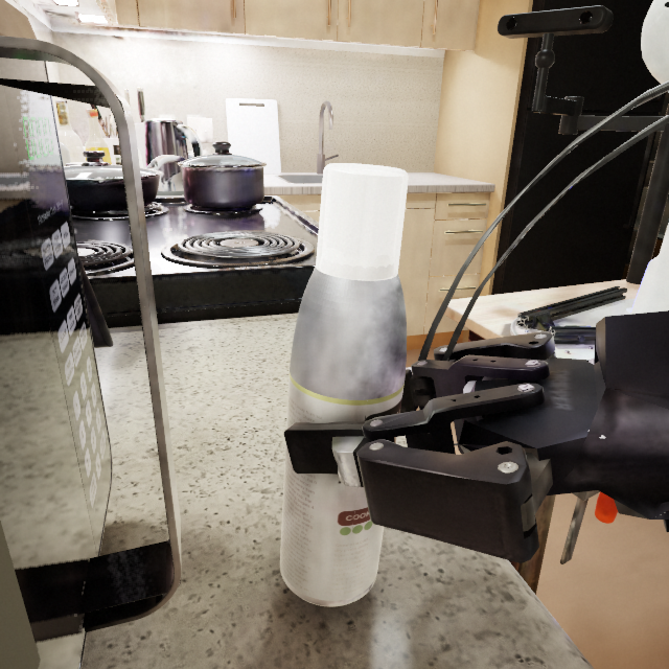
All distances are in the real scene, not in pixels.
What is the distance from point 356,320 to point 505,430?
68mm

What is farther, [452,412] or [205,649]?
[205,649]

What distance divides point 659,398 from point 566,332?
0.595 m

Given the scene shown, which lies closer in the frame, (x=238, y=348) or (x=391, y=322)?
(x=391, y=322)

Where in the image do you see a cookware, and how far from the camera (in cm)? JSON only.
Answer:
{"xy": [98, 167], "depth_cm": 107.2}

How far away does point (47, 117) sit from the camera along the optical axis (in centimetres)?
21.7

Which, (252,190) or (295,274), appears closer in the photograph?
(295,274)

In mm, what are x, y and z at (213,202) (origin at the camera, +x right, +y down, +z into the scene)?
(-262, -287, 1127)

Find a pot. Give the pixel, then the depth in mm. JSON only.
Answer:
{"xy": [204, 183], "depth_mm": 1115}

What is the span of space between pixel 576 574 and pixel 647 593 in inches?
6.69

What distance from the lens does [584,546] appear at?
58.69 inches

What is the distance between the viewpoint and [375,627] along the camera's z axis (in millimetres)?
264

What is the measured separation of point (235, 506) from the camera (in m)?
0.345

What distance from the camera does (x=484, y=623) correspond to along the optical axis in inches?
10.54

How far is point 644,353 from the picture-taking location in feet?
0.556

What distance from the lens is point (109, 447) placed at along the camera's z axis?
0.292 metres

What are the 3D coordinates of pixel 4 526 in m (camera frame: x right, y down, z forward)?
(-0.084, 0.049, 0.132)

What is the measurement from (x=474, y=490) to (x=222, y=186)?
106.7cm

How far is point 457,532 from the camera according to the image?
0.528 feet
